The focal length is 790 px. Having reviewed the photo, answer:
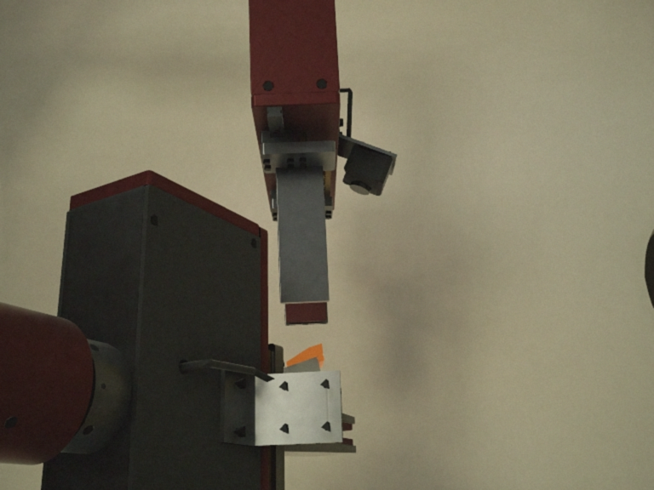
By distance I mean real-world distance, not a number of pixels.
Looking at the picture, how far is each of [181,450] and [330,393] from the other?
0.203ft

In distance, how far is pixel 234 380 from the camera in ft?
0.974

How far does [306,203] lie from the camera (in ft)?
1.333

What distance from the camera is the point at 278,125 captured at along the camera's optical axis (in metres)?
0.385

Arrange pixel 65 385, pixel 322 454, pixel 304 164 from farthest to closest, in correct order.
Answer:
pixel 304 164 → pixel 322 454 → pixel 65 385

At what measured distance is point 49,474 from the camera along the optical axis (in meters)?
0.266

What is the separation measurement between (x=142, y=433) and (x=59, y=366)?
40mm

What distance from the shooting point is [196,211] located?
301mm

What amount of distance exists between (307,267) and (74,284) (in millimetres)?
139

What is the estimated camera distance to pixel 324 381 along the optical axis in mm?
300

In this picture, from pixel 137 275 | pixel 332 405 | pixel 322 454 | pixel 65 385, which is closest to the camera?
pixel 65 385

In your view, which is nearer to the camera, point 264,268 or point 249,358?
point 249,358

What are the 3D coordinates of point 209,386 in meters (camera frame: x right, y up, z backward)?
(-0.043, -0.052, -0.287)

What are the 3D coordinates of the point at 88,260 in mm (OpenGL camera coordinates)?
(-87, -6, -287)

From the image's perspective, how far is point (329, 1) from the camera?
38.8 centimetres

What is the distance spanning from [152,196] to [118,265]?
28mm

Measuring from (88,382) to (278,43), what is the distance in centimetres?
20.7

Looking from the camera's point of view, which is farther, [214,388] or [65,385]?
[214,388]

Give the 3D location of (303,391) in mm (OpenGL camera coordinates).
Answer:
(-9, -56, -302)

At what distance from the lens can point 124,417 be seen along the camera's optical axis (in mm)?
255

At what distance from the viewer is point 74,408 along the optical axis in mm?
232

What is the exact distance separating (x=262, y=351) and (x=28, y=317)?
0.361ft
